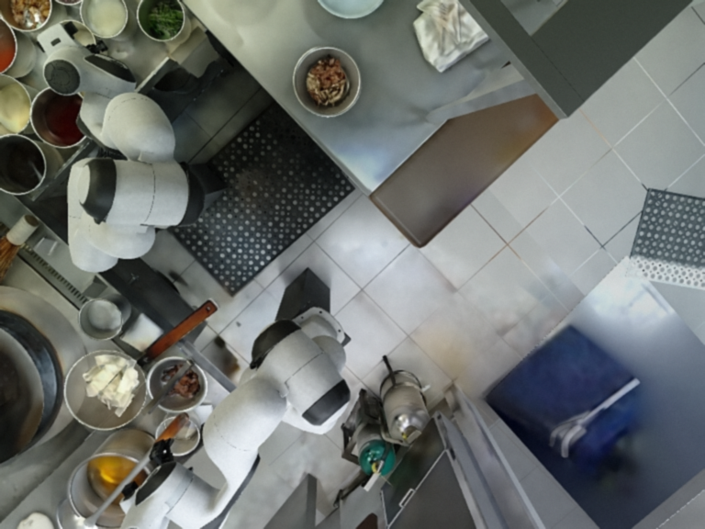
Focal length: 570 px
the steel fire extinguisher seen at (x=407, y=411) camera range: 7 feet.
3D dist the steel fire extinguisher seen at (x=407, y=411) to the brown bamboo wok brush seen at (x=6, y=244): 5 feet.
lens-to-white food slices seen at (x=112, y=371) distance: 6 feet.
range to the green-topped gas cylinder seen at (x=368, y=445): 7 feet.
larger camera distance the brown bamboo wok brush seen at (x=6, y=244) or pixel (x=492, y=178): Pixel (x=492, y=178).
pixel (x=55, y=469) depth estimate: 6 feet.
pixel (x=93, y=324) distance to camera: 5 feet.
